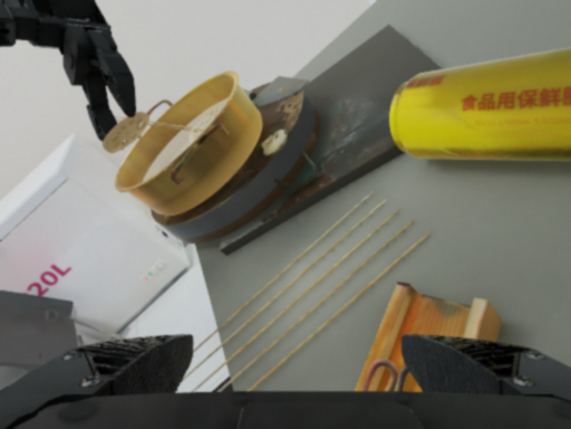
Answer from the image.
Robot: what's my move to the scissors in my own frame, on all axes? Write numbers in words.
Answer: right by eighty-six millimetres, then down by seventy-five millimetres, then forward by one hundred twenty-seven millimetres
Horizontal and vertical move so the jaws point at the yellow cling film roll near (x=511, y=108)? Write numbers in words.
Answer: right by two hundred nine millimetres, then up by one hundred sixty-seven millimetres
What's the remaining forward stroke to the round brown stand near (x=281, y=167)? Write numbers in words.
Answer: four hundred nineteen millimetres
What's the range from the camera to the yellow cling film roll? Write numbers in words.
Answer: three hundred forty-six millimetres
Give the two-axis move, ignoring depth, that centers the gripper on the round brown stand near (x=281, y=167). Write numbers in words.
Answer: left by twelve millimetres, then up by one hundred fifty-eight millimetres
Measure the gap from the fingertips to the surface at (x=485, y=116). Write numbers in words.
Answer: three hundred eleven millimetres
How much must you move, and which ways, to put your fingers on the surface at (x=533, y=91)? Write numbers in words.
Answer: right by two hundred twenty-one millimetres, then up by one hundred seventy-nine millimetres, then forward by one hundred forty-three millimetres
